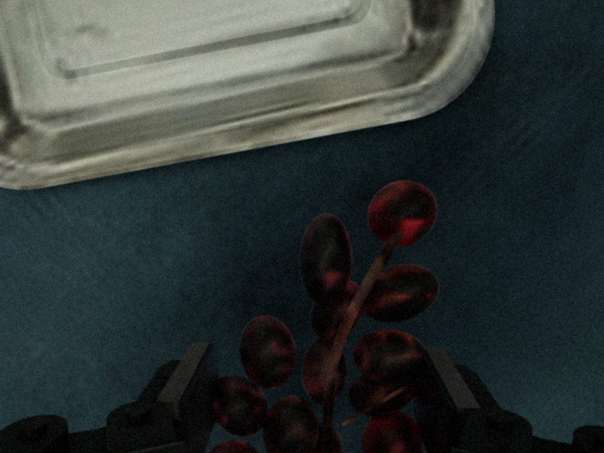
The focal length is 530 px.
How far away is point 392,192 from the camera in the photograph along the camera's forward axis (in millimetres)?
132

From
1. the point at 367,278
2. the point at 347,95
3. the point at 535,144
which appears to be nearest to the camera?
the point at 367,278

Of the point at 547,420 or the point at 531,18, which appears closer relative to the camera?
the point at 531,18

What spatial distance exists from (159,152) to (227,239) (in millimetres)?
44

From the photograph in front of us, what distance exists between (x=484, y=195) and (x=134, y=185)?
0.132 meters

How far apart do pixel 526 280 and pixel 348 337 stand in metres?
0.072

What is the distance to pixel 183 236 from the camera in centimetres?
20.2

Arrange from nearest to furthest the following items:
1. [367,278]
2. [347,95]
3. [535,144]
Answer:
[367,278] < [347,95] < [535,144]

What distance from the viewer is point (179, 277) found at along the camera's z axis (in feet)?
0.670

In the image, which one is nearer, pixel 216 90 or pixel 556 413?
pixel 216 90

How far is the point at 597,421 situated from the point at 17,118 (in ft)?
0.830

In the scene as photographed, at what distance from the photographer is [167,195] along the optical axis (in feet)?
0.654

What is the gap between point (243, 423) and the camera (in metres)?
0.144

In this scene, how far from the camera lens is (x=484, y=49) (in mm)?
175

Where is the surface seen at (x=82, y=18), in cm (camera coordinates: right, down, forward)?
(-7.7, -7.3, 18.7)

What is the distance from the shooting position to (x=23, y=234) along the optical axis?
200 mm

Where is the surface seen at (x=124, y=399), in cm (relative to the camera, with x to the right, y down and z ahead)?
(-7.0, 6.9, 21.1)

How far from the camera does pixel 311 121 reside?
6.96 inches

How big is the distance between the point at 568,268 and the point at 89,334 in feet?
0.615

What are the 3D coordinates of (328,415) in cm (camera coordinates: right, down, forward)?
(0.7, 5.0, 14.1)

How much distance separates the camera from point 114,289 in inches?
8.04

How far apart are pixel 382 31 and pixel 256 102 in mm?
53
